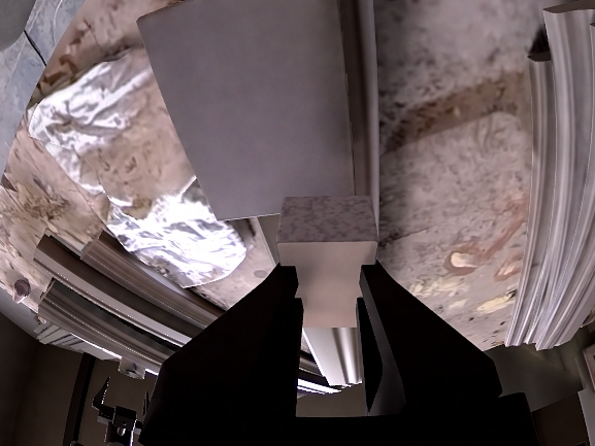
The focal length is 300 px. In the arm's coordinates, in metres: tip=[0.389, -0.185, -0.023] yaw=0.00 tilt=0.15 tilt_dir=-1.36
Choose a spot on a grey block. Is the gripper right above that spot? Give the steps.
Grey block: at (245, 89)
Where the gripper would land: (326, 207)
Offset right in the image: about -0.027 m
Offset up in the image: about 0.060 m
Image right, in the arm's axes = (cos(yaw), sin(yaw)) = (cos(0.00), sin(0.00)) = (1.000, 0.000)
Image up, in the arm's axes = (-sin(yaw), cos(yaw)) = (0.000, 1.000)
Move = offset right * image right + offset up * image up = -0.027 * (1.000, 0.000) + 0.060 * (0.000, 1.000) = (-0.027, 0.060) m
New position = tip + move = (0.389, -0.185) + (-0.027, 0.060) = (0.362, -0.125) m
Distance to move = sqrt((-0.027)^2 + 0.060^2) = 0.066 m
Lined up (within 0.02 m)? 0.066 >= 0.02, so no
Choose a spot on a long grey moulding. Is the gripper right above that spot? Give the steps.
Long grey moulding: at (65, 265)
Where the gripper would land: (326, 207)
Offset right in the image: about -0.284 m
Offset up in the image: about -0.100 m
Image right, in the arm's axes = (cos(yaw), sin(yaw)) = (cos(0.00), sin(0.00)) = (1.000, 0.000)
Image up, in the arm's axes = (-sin(yaw), cos(yaw)) = (0.000, 1.000)
Move = offset right * image right + offset up * image up = -0.284 * (1.000, 0.000) + (-0.100) * (0.000, 1.000) = (-0.284, -0.100) m
New position = tip + move = (0.389, -0.185) + (-0.284, -0.100) = (0.105, -0.285) m
Distance to move = sqrt((-0.284)^2 + (-0.100)^2) = 0.301 m
Lined up (within 0.02 m)? 0.301 >= 0.02, so no
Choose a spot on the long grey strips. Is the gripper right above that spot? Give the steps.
Long grey strips: at (75, 313)
Where the gripper would land: (326, 207)
Offset right in the image: about -0.353 m
Offset up in the image: about -0.201 m
Image right, in the arm's axes = (cos(yaw), sin(yaw)) = (cos(0.00), sin(0.00)) = (1.000, 0.000)
Image up, in the arm's axes = (-sin(yaw), cos(yaw)) = (0.000, 1.000)
Move = offset right * image right + offset up * image up = -0.353 * (1.000, 0.000) + (-0.201) * (0.000, 1.000) = (-0.353, -0.201) m
New position = tip + move = (0.389, -0.185) + (-0.353, -0.201) = (0.036, -0.386) m
Distance to move = sqrt((-0.353)^2 + (-0.201)^2) = 0.406 m
Lined up (within 0.02 m)? 0.406 >= 0.02, so no
